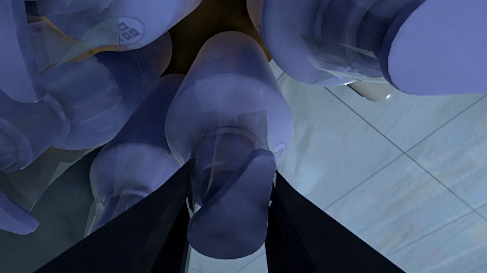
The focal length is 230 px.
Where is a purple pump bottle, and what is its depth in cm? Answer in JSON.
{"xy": [241, 151], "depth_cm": 8.2}
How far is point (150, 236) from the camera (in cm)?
5.6
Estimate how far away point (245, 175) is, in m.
0.071
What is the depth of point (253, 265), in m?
1.717
